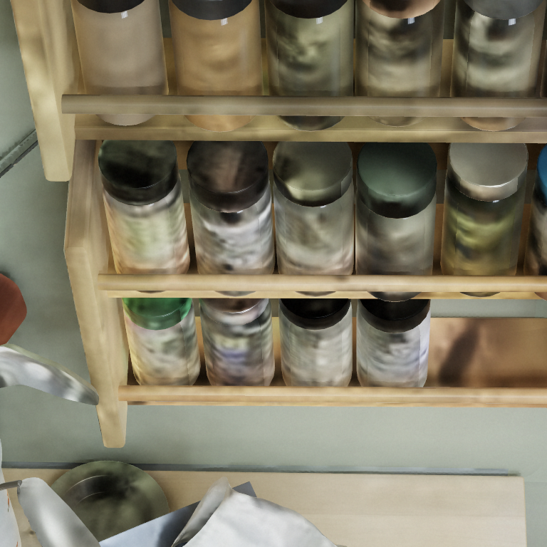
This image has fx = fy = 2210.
Operator: In this image, which is closer: the silver metal utensil seen at x=46, y=523 or point x=455, y=526?
Robot: The silver metal utensil seen at x=46, y=523
Operator: between point x=501, y=478 and point x=113, y=340 which is further from camera
Robot: Point x=501, y=478
Operator: In this photo, does point x=545, y=287 lie less than 3 meters from the point the shot was taken from? (Y/N)
Robot: Y
